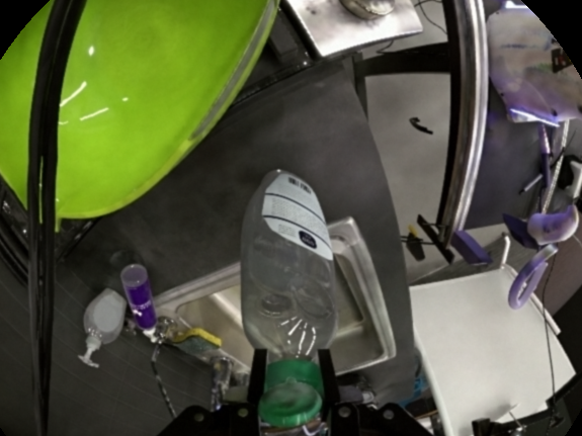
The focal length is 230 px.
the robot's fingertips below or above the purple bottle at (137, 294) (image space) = Below.
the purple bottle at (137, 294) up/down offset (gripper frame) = 0.078 m down.
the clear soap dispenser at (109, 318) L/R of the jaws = Left.
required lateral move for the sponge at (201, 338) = Left.
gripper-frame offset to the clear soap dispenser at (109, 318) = 0.349 m left, 0.143 m down, 0.195 m forward.
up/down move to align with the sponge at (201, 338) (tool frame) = 0.218 m down.
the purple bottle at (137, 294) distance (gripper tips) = 0.325 m.
